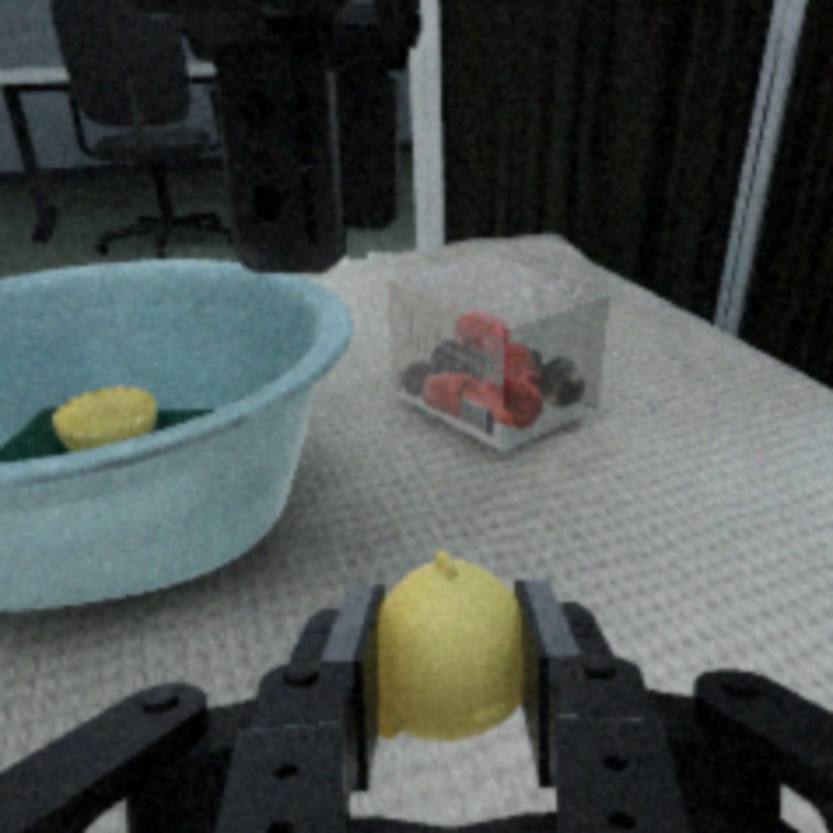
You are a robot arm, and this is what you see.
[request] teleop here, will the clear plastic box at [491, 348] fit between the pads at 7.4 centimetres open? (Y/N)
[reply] N
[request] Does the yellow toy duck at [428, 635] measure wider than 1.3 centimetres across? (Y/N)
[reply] Y
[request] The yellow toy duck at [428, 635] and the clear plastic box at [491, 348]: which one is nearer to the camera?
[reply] the yellow toy duck
